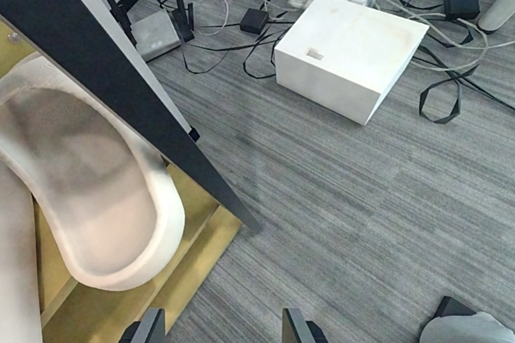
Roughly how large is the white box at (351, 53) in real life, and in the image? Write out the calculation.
Actual size ≈ 28.6 cm
Edge pixels: (293, 25), (399, 77)
Apparent size = √((399 − 293)² + (77 − 25)²) = 118 px
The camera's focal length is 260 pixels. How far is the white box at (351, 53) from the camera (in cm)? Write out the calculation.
Depth = focal length × actual size ÷ apparent size = 260 × 28.6 ÷ 118 = 63.0 cm
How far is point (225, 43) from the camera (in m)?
0.91
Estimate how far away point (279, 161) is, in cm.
71.7
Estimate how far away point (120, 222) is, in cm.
20.1
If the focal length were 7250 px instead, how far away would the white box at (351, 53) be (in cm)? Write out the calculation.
Depth = focal length × actual size ÷ apparent size = 7250 × 28.6 ÷ 118 = 1757.2 cm
